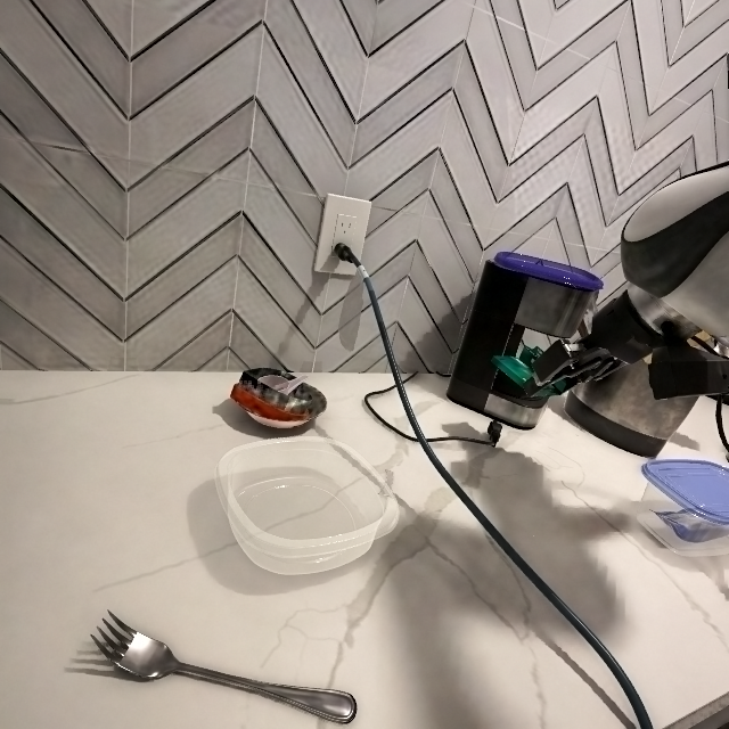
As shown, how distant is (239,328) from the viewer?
0.763 meters

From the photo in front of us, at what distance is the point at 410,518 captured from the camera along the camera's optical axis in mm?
539

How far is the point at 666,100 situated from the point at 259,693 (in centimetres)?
115.2

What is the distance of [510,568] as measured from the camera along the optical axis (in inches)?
19.63

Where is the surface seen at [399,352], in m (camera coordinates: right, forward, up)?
(0.066, 0.915, 0.023)

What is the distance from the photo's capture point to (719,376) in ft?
1.682

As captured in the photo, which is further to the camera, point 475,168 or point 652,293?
point 475,168

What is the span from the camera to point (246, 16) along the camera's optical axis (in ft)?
1.953

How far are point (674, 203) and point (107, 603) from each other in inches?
20.88

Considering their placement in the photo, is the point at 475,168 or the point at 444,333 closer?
the point at 475,168

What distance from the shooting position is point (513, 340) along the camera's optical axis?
909 mm

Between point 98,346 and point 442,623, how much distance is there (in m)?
0.581

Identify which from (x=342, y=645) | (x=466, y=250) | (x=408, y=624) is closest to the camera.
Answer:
(x=342, y=645)

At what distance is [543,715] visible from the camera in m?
0.361

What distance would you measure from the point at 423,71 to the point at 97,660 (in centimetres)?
79.2

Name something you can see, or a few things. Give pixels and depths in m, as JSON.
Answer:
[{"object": "clear container", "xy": [285, 507], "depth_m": 0.511}, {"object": "purple lid", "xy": [591, 283], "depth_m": 0.714}, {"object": "blue lid", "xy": [706, 497], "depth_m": 0.578}, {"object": "cord", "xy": [612, 664], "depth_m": 0.383}, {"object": "silver fork", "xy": [144, 657], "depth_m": 0.334}]

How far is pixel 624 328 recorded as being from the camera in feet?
1.717

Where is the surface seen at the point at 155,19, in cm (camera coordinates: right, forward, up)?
(-24.5, 56.1, 40.3)
